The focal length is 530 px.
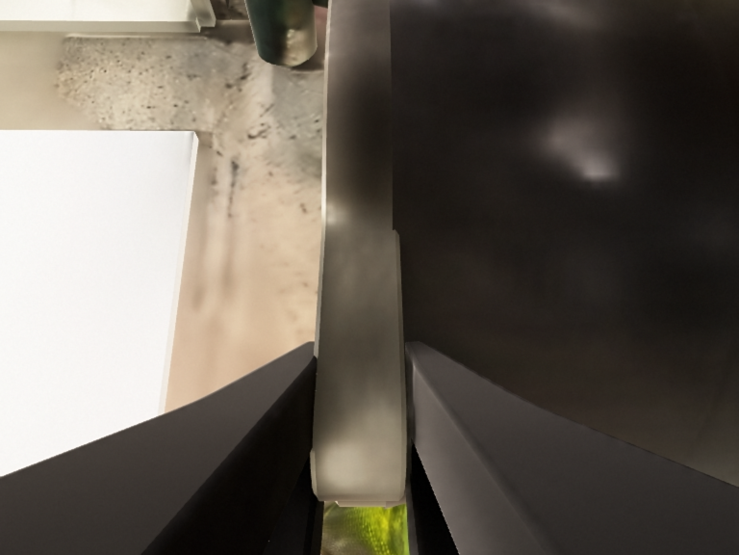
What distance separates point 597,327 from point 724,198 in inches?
0.98

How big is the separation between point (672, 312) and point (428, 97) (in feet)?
0.15

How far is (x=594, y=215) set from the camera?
0.07 metres

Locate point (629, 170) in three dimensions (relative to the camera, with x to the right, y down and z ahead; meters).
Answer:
(0.036, -0.015, 0.075)

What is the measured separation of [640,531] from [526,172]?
59 mm

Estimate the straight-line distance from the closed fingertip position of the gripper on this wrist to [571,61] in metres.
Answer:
0.06

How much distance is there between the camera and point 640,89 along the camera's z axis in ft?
0.26

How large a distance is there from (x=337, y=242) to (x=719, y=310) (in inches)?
2.17

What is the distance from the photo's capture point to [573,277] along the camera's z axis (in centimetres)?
7.5

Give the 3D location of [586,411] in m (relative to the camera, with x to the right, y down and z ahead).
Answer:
(0.033, 0.021, 0.082)

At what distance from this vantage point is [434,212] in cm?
7.4

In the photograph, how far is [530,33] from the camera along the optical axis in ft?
0.27

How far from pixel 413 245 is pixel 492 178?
0.58 inches

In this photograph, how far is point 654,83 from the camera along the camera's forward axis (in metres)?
0.08

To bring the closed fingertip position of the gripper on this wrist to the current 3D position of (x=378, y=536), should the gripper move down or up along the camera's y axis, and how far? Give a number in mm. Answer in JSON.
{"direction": "down", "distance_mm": 116}

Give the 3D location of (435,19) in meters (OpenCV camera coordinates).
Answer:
(0.010, -0.040, 0.084)

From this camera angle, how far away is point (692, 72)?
0.258ft

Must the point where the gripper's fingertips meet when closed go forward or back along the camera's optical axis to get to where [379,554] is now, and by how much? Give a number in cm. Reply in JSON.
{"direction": "forward", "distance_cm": 19.3}

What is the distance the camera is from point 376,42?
7.9 centimetres

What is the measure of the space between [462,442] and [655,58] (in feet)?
0.24

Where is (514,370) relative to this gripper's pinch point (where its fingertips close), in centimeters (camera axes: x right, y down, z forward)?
(2.2, -0.1, 0.0)

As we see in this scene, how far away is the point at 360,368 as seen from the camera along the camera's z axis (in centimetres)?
6.1
